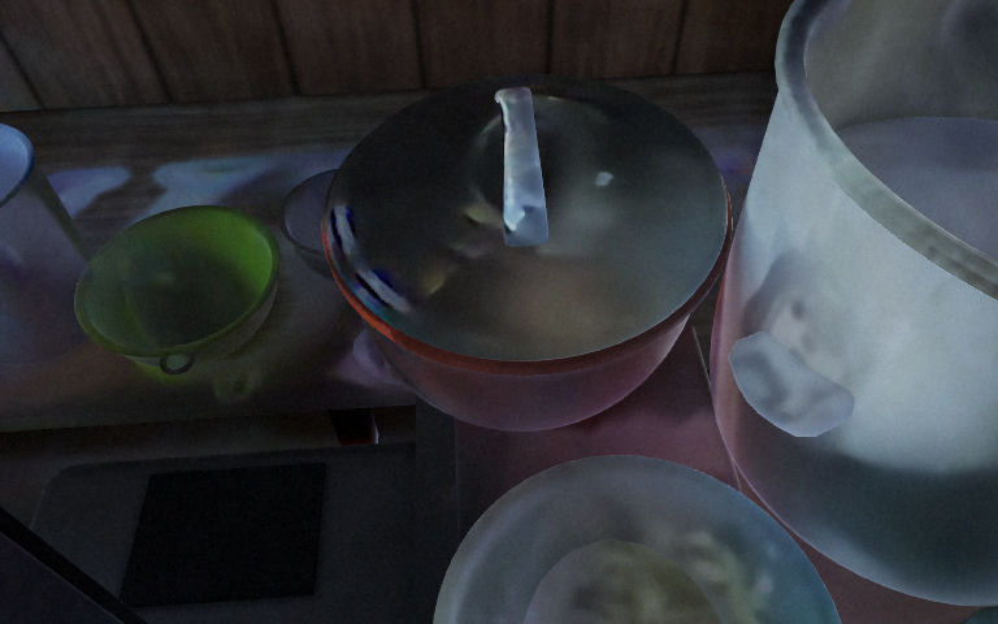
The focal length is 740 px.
Need depth of the pot lid at (491,195) from the camera.
A. 82.4 inches
B. 19.0 inches
C. 9.1 inches
D. 39.5 inches
Answer:
B. 19.0 inches
how wide the pot lid at (491,195) is?
A. 10.6 inches
B. 17.2 inches
Answer:
A. 10.6 inches
How far away does the cooking pot at (569,394) sit from the point where this was shot?
A. 35.4 inches
B. 18.9 inches
C. 10.1 inches
Answer:
B. 18.9 inches
